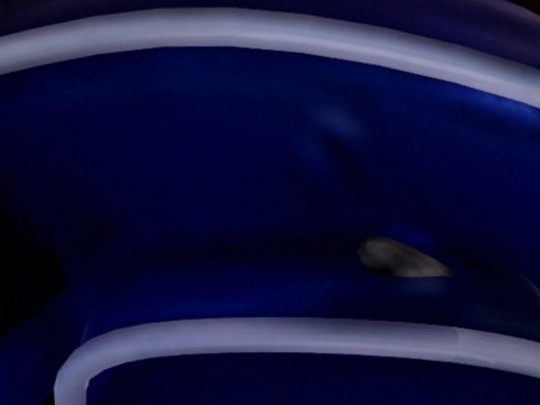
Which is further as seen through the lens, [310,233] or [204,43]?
[310,233]

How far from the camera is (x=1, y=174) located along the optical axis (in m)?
0.085

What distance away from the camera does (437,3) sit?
8.2cm

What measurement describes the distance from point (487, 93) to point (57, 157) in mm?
52

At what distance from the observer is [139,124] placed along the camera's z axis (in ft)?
0.258

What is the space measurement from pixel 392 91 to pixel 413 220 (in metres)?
0.022

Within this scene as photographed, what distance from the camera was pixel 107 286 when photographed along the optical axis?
98 millimetres

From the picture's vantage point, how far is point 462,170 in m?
0.082

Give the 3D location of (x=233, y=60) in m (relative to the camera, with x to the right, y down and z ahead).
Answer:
(-0.004, -0.016, 0.072)

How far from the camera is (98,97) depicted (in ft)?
0.250

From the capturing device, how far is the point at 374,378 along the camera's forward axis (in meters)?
0.089

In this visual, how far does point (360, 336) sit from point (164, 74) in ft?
0.127

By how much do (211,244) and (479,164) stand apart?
0.037 m

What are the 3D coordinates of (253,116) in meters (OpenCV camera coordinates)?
(-0.002, -0.010, 0.077)

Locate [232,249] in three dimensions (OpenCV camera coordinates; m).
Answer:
(-0.005, 0.007, 0.093)

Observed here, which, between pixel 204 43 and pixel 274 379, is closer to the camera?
pixel 204 43

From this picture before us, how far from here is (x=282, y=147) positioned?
8.0 centimetres

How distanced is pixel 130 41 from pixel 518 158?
0.159ft

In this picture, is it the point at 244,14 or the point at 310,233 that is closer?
the point at 244,14

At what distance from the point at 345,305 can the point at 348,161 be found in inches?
0.75

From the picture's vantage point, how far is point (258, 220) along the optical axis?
0.089m
